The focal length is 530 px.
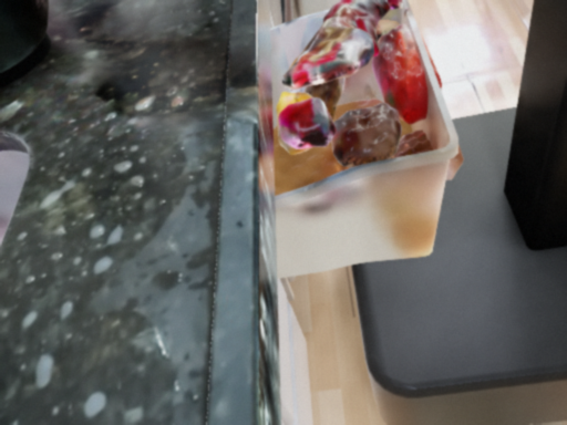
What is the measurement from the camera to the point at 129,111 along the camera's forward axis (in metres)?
0.34

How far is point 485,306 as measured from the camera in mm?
854

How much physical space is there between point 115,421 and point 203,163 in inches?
5.58

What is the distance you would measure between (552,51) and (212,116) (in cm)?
52.8

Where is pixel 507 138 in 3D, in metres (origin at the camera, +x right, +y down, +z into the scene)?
(0.448, -0.147, 1.059)

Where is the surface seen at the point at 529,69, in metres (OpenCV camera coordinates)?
(0.347, -0.202, 0.746)

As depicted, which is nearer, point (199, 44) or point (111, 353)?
point (111, 353)

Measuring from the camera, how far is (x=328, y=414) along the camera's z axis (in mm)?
1117

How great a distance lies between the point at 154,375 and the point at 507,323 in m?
0.74

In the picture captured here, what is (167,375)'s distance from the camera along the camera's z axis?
22.1cm

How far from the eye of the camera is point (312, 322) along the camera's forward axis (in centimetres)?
125.7

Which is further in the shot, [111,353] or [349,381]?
[349,381]

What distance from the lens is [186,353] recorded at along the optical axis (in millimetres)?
226

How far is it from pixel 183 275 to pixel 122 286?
0.101ft

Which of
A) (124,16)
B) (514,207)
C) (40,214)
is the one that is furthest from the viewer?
(514,207)

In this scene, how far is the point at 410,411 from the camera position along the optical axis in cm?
85.2

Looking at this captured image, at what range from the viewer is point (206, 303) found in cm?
23.9
